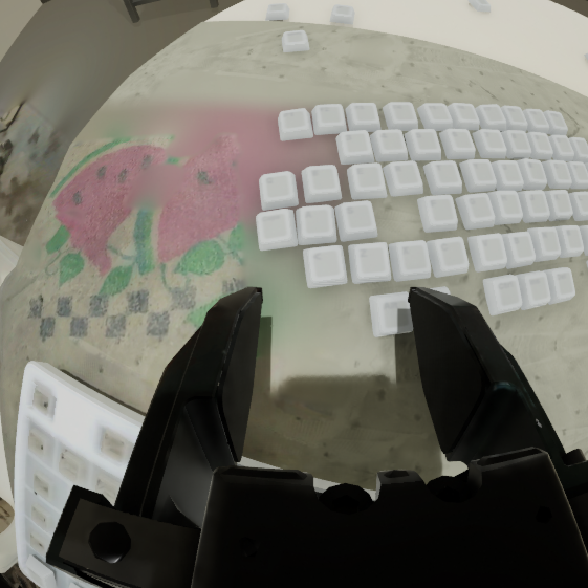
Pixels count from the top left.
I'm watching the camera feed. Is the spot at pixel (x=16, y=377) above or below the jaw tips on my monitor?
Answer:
below
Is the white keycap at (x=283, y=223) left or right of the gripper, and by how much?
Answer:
left by 2.1 centimetres
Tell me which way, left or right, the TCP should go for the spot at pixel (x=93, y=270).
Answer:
left
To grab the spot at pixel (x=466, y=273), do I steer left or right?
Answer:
right
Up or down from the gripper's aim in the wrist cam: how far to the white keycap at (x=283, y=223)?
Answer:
up by 0.9 centimetres
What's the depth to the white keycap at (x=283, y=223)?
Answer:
about 13.5 centimetres
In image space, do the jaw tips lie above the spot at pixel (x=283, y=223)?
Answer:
no
